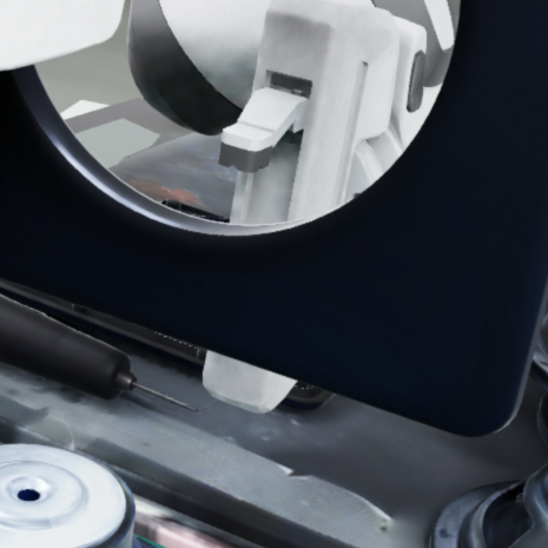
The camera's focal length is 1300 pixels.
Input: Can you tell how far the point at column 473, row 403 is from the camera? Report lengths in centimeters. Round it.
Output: 46 centimeters
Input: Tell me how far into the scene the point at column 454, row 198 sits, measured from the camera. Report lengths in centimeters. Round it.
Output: 44 centimeters
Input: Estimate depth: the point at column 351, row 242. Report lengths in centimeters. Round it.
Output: 46 centimeters
